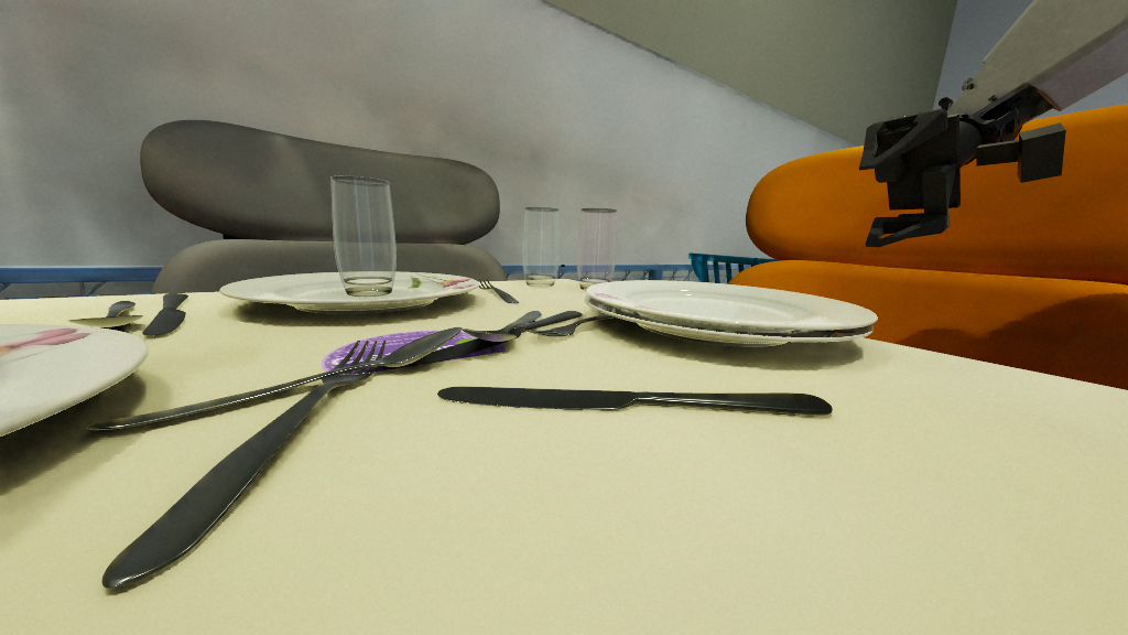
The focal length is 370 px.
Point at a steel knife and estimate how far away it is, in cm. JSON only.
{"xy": [527, 398], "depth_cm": 20.0}
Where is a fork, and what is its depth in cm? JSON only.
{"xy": [192, 505], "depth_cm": 11.3}
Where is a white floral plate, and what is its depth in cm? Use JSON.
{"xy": [45, 380], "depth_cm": 15.6}
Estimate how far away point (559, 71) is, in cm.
121.6
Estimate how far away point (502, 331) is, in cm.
31.7
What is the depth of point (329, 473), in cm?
13.6
